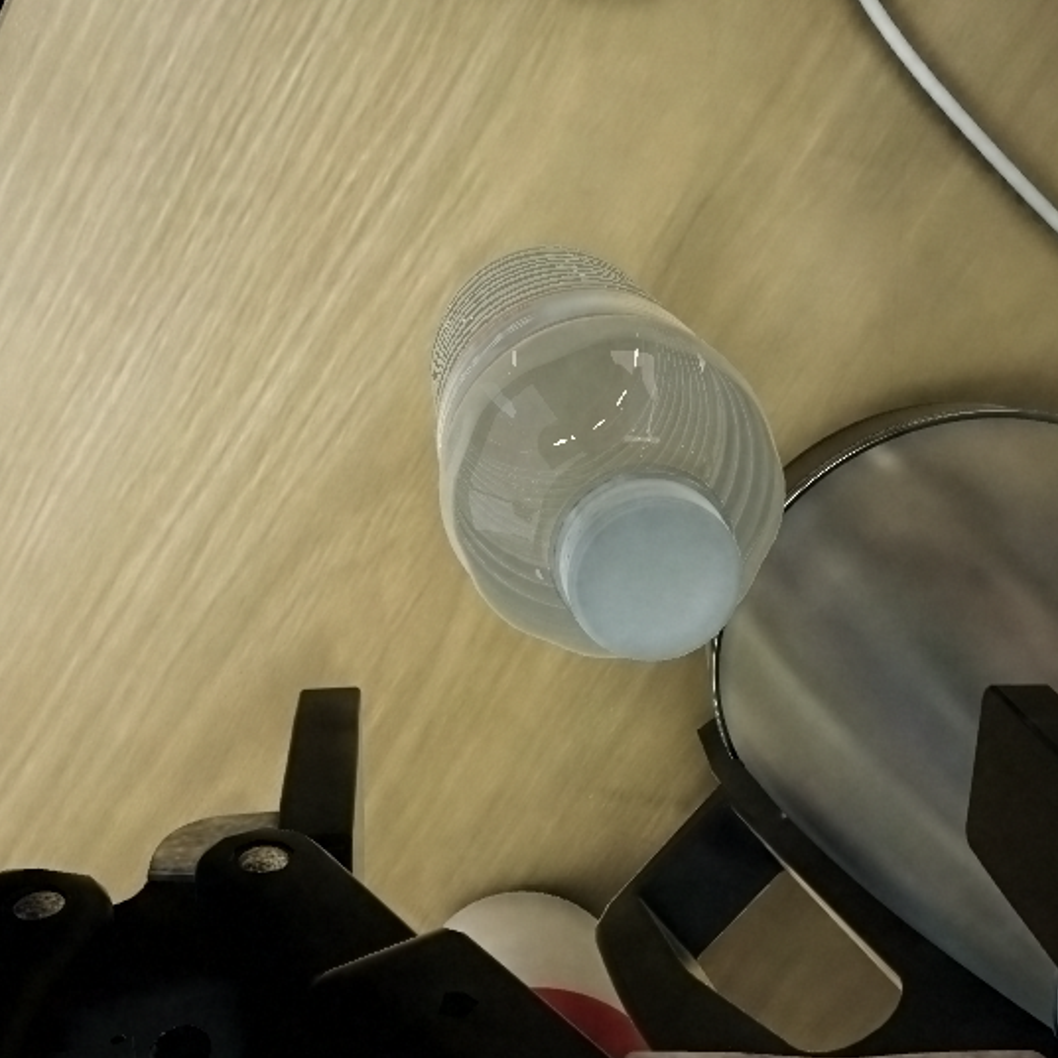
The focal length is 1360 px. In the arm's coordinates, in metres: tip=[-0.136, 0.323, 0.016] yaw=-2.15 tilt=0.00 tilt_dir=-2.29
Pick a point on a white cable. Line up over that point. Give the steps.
White cable: at (970, 129)
Where the gripper would land: (607, 603)
Gap right in the picture ≈ 0.119 m
Gap up in the picture ≈ 0.063 m
Picture right, in the arm's axes = (cos(yaw), sin(yaw)) = (cos(-2.15), sin(-2.15)) = (-0.547, -0.837)
Picture up, in the arm's axes = (-sin(yaw), cos(yaw)) = (0.837, -0.547)
Move = gap right × picture right + gap up × picture up = 0.119 × (-0.547, -0.837) + 0.063 × (0.837, -0.547) = (-0.012, -0.134) m
Target = tip + move = (-0.136, 0.323) + (-0.012, -0.134) = (-0.148, 0.189) m
Distance to move = √((-0.012)² + (-0.134)²) = 0.135 m
Lined up before moving (within 0.02 m)? 0.135 ≥ 0.02, so no
